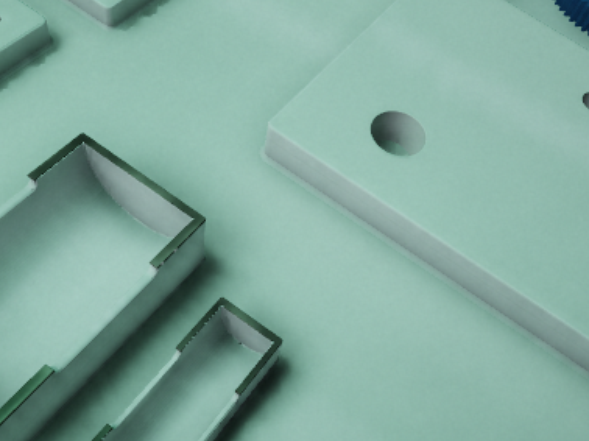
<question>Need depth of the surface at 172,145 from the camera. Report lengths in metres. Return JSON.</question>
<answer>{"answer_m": 0.20}</answer>
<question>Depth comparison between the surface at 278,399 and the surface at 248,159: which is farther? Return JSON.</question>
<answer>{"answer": "surface at 248,159"}</answer>
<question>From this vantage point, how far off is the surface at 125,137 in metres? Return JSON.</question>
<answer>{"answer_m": 0.20}</answer>
